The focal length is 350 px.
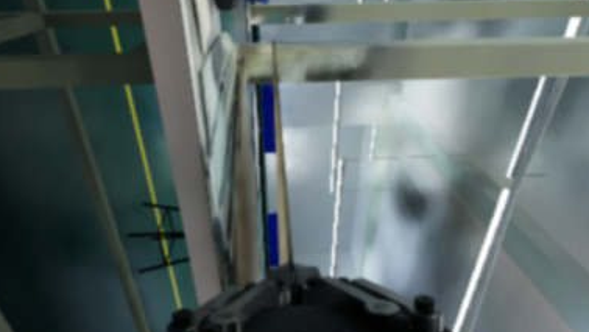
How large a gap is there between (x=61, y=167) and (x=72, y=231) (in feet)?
0.909

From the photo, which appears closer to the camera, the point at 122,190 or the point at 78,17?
the point at 78,17

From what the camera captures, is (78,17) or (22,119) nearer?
(78,17)

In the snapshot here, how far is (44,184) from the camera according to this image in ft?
4.155

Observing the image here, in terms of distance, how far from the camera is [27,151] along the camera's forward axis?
1177 millimetres

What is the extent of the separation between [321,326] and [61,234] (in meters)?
1.577

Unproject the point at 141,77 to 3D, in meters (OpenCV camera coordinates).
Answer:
(-0.231, -0.133, 0.509)

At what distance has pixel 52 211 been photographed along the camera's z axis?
4.298 feet

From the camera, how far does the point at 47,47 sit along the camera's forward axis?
99.9cm

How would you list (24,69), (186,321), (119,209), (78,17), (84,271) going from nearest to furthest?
(186,321) < (24,69) < (78,17) < (84,271) < (119,209)

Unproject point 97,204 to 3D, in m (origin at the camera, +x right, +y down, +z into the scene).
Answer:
(-0.748, 0.145, 1.298)

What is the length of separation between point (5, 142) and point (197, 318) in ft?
4.327

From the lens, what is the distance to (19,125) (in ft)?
3.743

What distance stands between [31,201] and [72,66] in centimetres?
96.4

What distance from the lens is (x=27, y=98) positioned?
46.50 inches

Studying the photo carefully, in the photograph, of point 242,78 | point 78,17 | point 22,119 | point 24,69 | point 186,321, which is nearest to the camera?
point 186,321

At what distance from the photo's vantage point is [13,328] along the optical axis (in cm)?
109.9

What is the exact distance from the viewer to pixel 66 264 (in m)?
1.395

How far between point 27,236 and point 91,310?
1.929ft

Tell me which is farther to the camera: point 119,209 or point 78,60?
point 119,209

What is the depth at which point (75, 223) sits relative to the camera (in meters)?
1.469

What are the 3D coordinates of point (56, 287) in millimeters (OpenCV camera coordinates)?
(-920, 467, 1330)

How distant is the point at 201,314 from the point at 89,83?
1.668 ft
